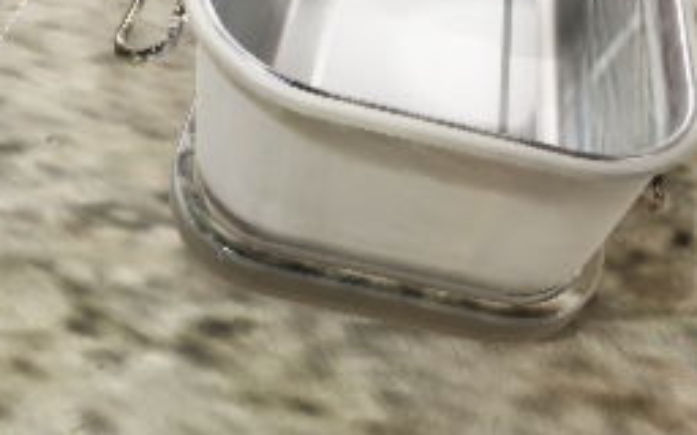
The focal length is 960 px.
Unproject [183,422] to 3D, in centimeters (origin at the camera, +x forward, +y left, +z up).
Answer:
(22.3, 3.8, -4.7)

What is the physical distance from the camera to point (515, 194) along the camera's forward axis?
21.0 cm

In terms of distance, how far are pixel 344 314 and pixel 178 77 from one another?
92 millimetres

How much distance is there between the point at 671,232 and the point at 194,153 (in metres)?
0.15

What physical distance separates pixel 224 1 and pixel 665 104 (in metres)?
0.11

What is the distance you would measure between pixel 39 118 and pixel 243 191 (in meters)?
0.08

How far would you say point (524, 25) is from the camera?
0.32 metres

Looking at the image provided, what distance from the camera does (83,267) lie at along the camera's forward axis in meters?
0.24

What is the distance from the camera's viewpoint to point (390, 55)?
11.57 inches

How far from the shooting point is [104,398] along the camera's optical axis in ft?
0.73

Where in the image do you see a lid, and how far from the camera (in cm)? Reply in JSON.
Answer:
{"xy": [306, 284], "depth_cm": 23.8}

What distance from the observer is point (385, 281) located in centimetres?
24.0

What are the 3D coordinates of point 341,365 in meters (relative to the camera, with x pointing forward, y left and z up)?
(0.240, 0.002, -0.037)

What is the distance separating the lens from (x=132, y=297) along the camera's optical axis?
241 mm

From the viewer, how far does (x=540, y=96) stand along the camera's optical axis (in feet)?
0.98

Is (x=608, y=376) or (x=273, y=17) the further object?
(x=273, y=17)
